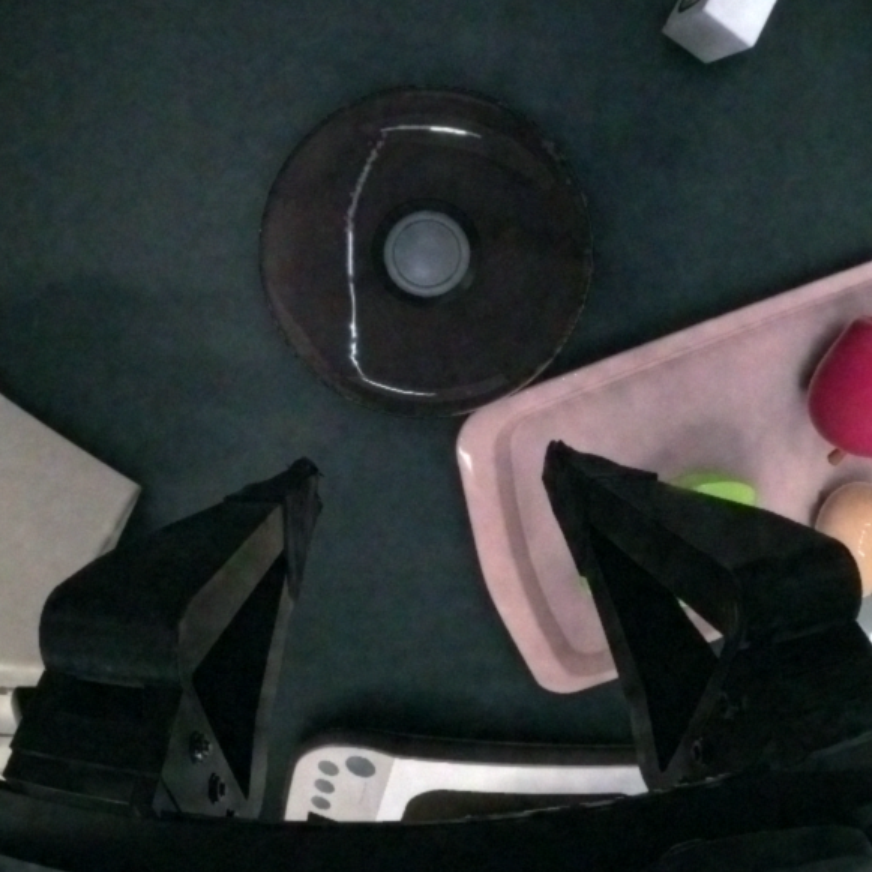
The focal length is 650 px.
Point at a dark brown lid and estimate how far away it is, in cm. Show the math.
Pixel: (429, 311)
Endpoints: (307, 132), (544, 369)
Span in the image = √((544 − 307)² + (369 − 132)²) = 335 px
Actual span ≈ 11.1 cm
Distance = focal length × actual span ÷ span in the image = 650 × 11.1 ÷ 335 = 21.5 cm
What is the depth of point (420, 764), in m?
0.240
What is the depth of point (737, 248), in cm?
22.7
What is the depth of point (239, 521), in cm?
10.4
